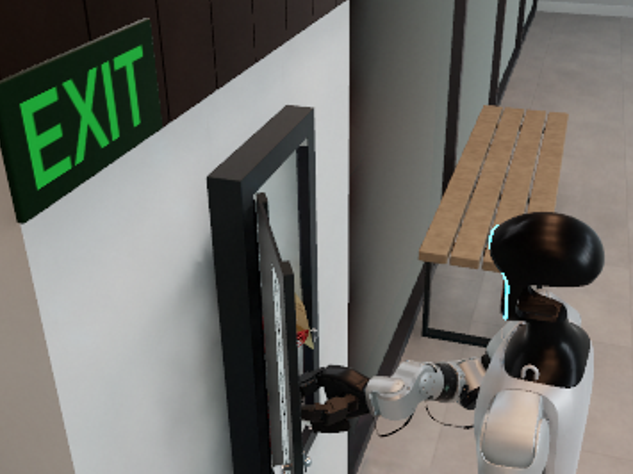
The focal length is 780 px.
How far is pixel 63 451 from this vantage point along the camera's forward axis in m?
0.810

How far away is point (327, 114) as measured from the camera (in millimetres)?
1475

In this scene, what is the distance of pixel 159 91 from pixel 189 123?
0.106 metres

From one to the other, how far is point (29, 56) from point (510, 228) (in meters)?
0.585

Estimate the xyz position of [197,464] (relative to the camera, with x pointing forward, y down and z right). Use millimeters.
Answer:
(1121, 325, -170)

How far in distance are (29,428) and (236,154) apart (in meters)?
0.450

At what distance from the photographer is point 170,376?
3.279ft

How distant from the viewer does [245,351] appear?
1.136 m

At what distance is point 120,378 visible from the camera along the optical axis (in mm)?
881

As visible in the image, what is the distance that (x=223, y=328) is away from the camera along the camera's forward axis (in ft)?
3.700

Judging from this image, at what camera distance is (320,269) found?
1.578 meters

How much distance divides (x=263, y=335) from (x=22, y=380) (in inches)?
17.16

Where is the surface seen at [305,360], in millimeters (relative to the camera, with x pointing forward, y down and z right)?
(1454, 231, -19)

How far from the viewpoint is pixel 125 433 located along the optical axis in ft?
2.987
